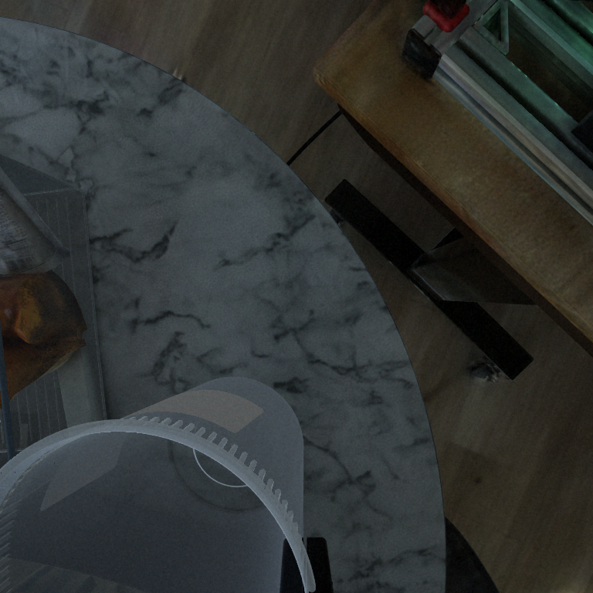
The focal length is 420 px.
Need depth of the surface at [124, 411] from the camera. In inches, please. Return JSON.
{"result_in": 16}
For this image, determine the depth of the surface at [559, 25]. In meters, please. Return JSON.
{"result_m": 0.37}
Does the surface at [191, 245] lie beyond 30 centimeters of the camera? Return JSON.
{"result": true}
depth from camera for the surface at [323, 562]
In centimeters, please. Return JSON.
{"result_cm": 13}
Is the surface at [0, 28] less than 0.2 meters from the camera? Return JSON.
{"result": false}
